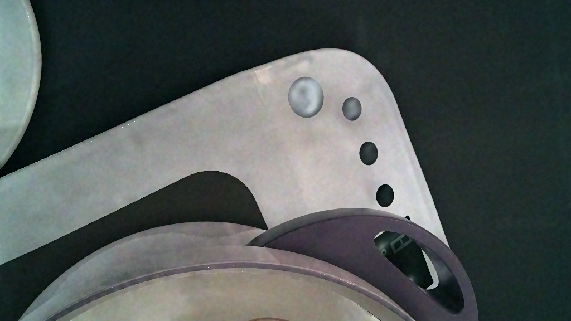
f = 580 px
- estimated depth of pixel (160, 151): 15.5 cm
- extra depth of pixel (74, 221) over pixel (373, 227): 3.2 cm
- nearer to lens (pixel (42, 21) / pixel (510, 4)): pixel (42, 21)
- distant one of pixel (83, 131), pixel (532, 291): pixel (532, 291)
